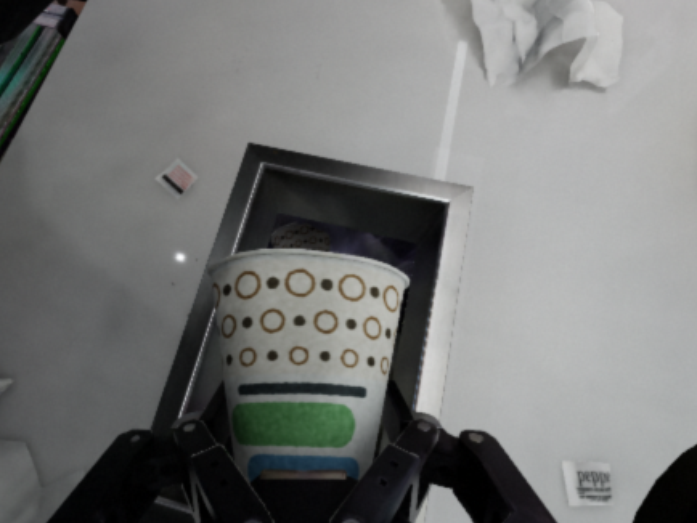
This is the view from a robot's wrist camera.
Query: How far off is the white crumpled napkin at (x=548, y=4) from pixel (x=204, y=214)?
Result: about 0.33 metres
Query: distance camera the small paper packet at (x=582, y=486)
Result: about 0.19 metres
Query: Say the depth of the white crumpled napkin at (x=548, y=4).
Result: about 0.30 metres
